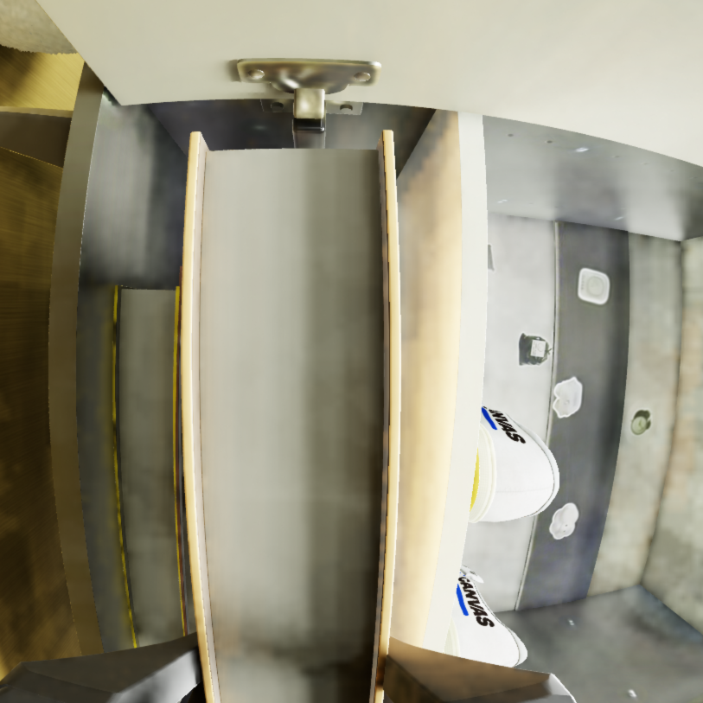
Is the yellow book at 162,606 still farther away than 3 inches along the line the tool tip is pointing? True or false?

true

Hey, is the hand aimed at the yellow book at 162,606 to within about 2 inches? True or false?

false

